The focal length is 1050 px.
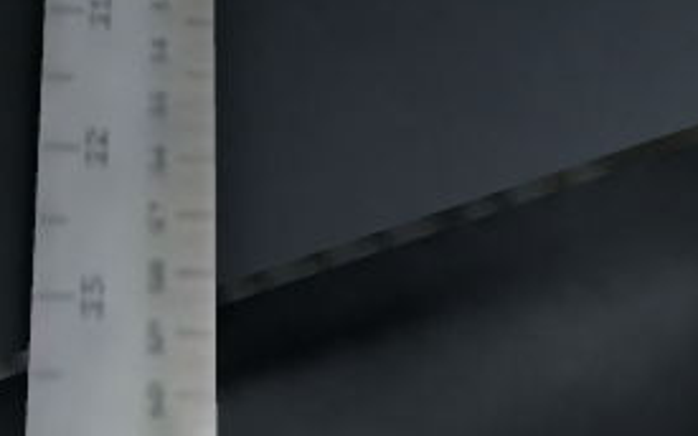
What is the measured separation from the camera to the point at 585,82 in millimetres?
201

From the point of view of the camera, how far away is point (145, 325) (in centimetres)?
16.6

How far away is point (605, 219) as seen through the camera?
26.34 inches

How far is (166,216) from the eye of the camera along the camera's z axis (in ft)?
0.562

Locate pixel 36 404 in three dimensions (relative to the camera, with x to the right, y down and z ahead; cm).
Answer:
(-4.8, 2.9, 15.8)

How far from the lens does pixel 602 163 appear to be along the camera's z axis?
0.206 metres

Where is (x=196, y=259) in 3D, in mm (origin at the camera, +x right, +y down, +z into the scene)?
(-25, 7, 171)

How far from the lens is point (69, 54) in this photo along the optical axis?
0.575 feet

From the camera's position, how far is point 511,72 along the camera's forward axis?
19.9 centimetres

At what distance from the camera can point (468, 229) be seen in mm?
647

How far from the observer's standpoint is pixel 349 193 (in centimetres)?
18.5

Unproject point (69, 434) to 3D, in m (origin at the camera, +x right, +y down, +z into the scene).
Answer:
(-0.043, 0.034, 0.158)

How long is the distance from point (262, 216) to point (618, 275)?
0.512 meters
